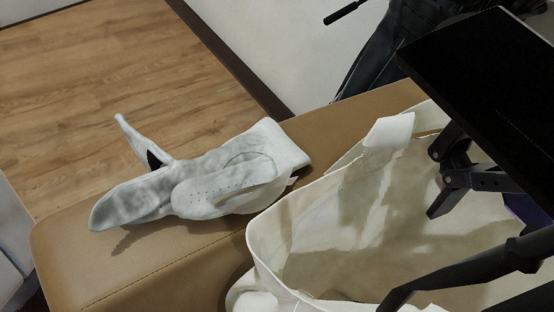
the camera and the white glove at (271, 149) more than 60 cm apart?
No.
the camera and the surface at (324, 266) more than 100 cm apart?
No.
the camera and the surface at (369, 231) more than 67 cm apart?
No.
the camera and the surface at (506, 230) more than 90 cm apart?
No.
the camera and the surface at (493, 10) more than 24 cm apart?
No.
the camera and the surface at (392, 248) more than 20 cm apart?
Yes.
